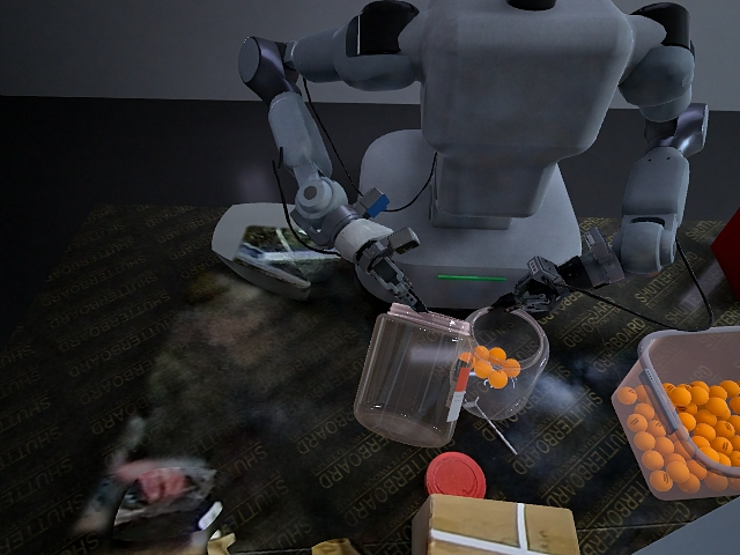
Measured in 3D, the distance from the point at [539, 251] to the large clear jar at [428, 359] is 53 centimeters.
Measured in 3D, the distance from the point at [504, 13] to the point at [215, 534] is 105 centimeters.
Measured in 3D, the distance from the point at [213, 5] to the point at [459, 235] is 137 centimeters.
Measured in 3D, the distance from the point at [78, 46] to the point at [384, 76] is 180 centimeters.
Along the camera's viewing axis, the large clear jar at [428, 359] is 75 centimeters out.
